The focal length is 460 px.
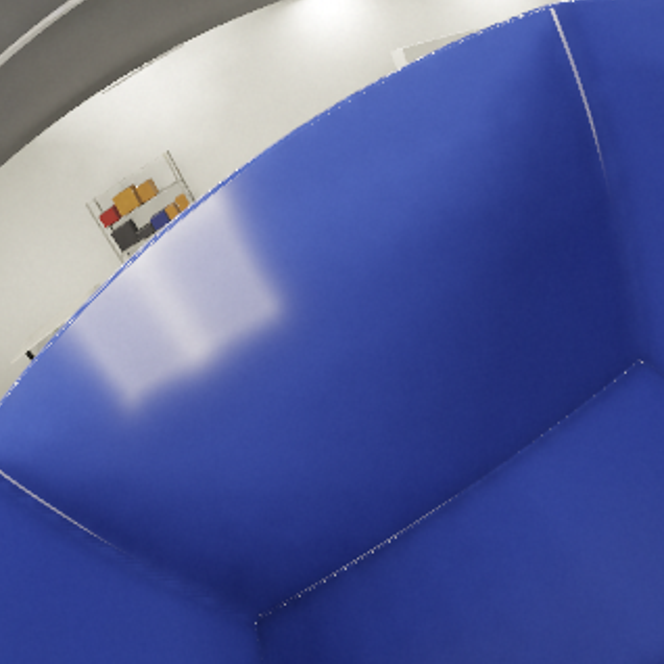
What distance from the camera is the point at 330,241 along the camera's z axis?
0.234 meters

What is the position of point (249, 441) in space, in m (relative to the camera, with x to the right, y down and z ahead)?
(-0.053, 0.068, 0.279)

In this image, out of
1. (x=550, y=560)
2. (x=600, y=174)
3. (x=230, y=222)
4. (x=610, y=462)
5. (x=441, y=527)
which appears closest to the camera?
(x=230, y=222)

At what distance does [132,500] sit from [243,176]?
218 mm

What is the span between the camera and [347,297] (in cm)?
25.1

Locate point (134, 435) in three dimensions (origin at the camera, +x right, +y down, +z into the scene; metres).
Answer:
(-0.122, 0.059, 0.257)

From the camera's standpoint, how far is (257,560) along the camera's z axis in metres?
0.332

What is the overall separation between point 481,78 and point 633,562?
0.315m

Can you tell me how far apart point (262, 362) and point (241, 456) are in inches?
2.74

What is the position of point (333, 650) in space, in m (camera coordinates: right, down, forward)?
(-0.008, 0.256, 0.307)

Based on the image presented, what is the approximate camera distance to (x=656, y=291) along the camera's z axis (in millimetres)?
266

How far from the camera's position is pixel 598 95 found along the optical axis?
211 mm

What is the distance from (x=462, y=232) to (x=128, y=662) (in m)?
0.345

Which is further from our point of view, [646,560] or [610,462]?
[610,462]

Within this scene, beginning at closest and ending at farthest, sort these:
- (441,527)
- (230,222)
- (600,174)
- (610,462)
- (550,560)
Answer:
1. (230,222)
2. (600,174)
3. (550,560)
4. (610,462)
5. (441,527)

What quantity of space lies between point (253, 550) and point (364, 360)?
7.14 inches

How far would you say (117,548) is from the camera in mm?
293

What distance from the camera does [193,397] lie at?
0.840 feet

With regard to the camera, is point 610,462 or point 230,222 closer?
point 230,222

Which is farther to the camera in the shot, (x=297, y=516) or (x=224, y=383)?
(x=297, y=516)

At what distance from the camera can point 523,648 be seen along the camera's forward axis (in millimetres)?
231

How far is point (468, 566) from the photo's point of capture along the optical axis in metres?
0.300

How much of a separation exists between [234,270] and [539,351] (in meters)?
0.214
